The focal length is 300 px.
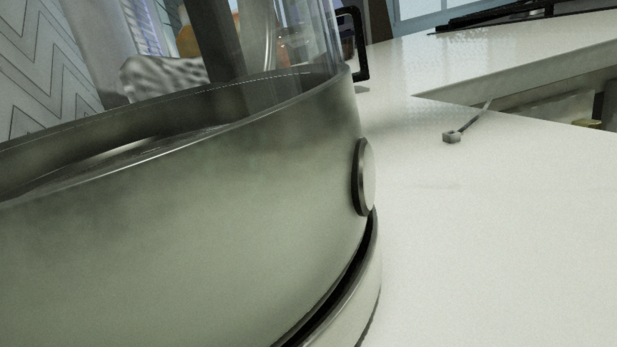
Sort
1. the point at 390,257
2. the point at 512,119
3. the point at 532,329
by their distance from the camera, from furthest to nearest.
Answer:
1. the point at 512,119
2. the point at 390,257
3. the point at 532,329

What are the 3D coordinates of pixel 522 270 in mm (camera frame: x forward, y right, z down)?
(101, 61, 28)

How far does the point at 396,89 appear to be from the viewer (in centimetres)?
37.0

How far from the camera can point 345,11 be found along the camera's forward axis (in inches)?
13.94

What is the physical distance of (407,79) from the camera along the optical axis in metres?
0.413

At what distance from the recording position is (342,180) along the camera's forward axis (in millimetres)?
67

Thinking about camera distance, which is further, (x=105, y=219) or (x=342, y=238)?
(x=342, y=238)

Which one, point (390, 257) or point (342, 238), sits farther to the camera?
point (390, 257)

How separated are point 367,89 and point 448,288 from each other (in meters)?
0.342

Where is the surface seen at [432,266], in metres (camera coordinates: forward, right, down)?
(0.107, 0.039, 0.030)

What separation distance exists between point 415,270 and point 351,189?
0.050m

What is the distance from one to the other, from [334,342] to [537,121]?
7.70 inches

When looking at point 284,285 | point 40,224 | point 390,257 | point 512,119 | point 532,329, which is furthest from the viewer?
point 512,119

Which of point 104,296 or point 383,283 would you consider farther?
point 383,283

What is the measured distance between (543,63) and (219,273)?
432mm

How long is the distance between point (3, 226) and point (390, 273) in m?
0.101

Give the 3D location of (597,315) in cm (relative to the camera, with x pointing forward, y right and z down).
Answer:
(8.6, 6.7, 3.4)

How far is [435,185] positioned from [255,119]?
5.01 inches

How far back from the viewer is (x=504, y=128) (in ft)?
0.668

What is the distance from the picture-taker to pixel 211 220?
0.044m

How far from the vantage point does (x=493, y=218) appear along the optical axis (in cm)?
12.6

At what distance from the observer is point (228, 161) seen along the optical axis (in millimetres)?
44

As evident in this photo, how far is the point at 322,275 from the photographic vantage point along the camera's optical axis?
0.064m
